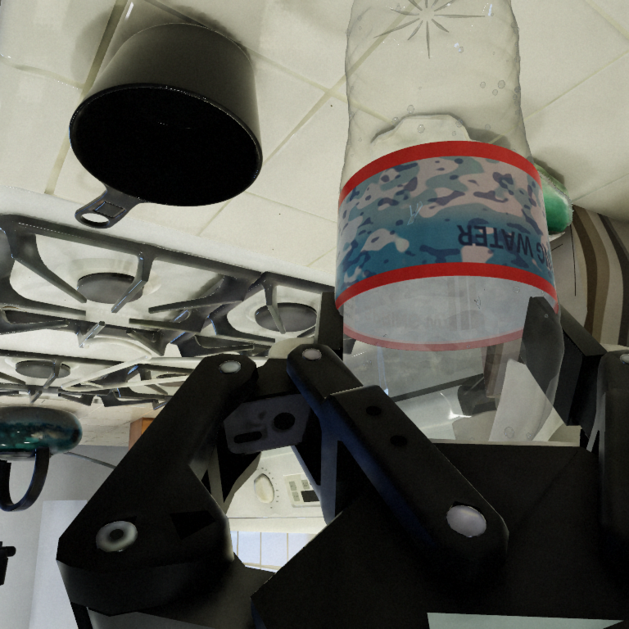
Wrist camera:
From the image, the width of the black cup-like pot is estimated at ninety-one millimetres.
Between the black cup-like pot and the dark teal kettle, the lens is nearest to the black cup-like pot.
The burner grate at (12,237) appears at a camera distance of four hundred five millimetres.
